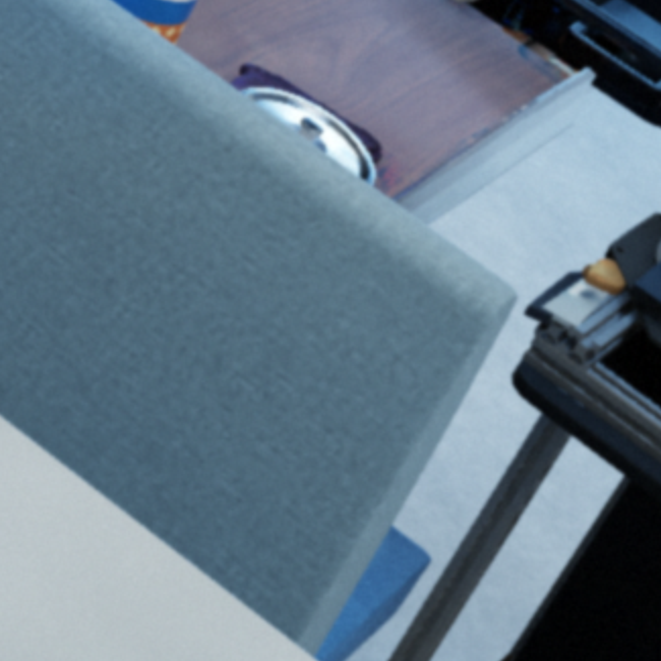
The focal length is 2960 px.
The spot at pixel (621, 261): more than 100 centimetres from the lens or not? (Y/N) Y.
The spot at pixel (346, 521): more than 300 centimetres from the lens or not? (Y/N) N.
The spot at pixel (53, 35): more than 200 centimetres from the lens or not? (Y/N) N.
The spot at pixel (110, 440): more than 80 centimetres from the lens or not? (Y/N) Y.
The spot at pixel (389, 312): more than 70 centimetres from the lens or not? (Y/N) Y.
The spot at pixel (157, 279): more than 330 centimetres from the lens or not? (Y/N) N.
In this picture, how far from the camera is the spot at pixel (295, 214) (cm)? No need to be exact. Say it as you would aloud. One hundred fifty-five centimetres.
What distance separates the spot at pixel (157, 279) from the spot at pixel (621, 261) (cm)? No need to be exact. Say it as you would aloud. Thirty-eight centimetres.
